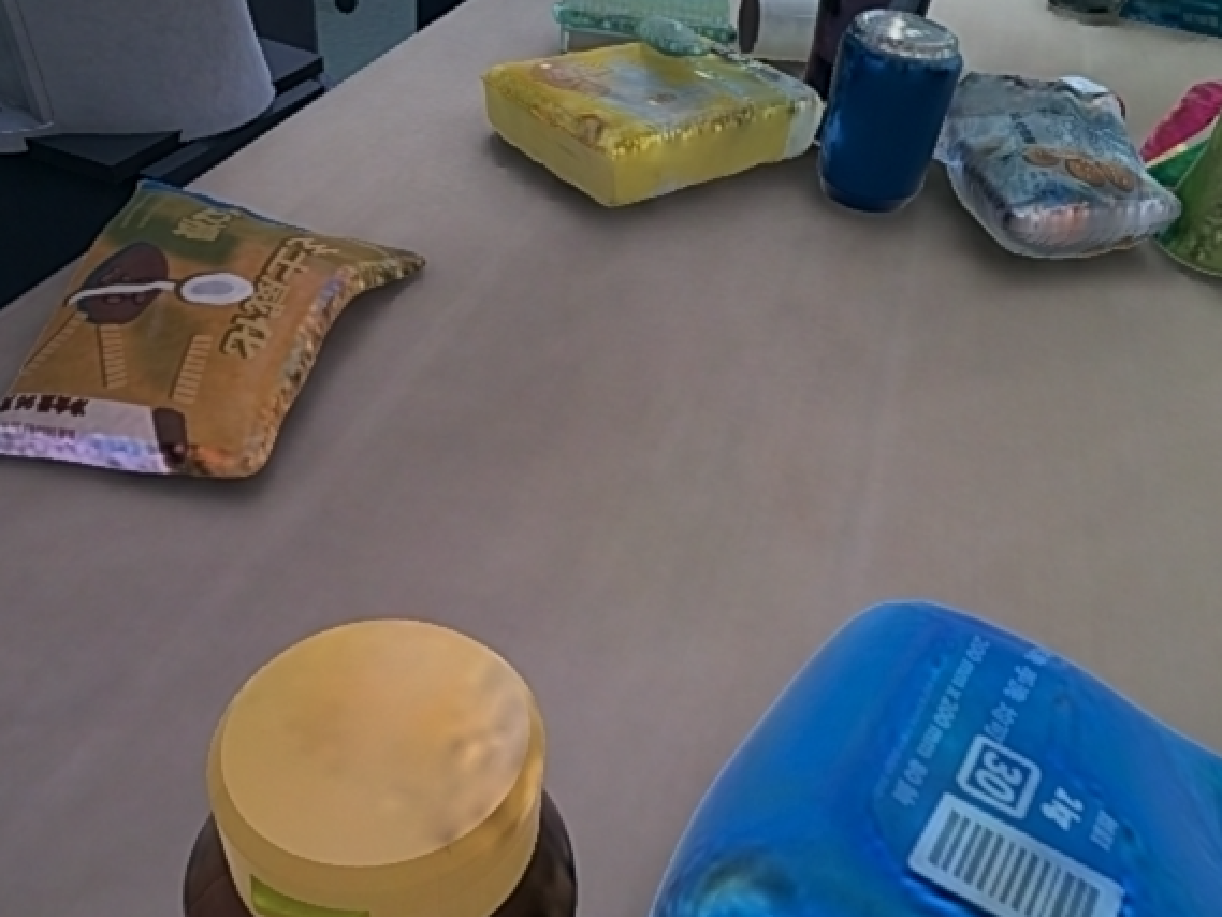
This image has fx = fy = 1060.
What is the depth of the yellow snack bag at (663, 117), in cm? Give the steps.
Actual size ≈ 17.0 cm
Opposite edges: (509, 143), (815, 93)
Size in the image = √((815 − 509)² + (143 − 93)²) = 310 px
Depth = focal length × actual size / size in the image = 1060 × 17.0 / 310 = 58.1 cm
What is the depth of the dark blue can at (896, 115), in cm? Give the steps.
Actual size ≈ 6.1 cm
Opposite edges: (829, 93), (940, 130)
Size in the image = √((940 − 829)² + (130 − 93)²) = 117 px
Depth = focal length × actual size / size in the image = 1060 × 6.1 / 117 = 55.3 cm
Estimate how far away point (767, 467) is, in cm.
40.0
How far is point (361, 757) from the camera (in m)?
0.13
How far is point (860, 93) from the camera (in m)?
0.53
